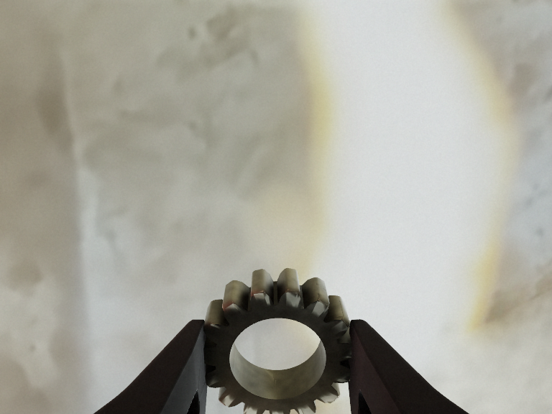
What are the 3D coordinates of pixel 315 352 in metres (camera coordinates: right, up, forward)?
(0.009, -0.033, 0.120)

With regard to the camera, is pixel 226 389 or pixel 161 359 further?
pixel 226 389

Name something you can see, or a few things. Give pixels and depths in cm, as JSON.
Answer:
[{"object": "small dark gear", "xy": [320, 378], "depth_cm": 11.1}]

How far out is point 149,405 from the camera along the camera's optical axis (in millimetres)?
74

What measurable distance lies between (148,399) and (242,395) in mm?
41

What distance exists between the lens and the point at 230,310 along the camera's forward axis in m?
0.106

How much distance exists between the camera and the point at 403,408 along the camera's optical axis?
0.238ft

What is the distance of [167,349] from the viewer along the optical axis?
93 mm

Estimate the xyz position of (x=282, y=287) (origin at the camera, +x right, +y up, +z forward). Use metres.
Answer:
(0.001, -0.016, 0.107)

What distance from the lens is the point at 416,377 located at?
0.269 ft

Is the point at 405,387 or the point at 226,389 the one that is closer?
the point at 405,387

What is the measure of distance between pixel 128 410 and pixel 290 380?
2.08 inches

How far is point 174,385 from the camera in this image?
0.080 metres

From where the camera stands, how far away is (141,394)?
7.7cm

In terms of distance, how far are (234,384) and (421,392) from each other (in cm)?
4.7

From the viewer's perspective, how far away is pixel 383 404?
81mm
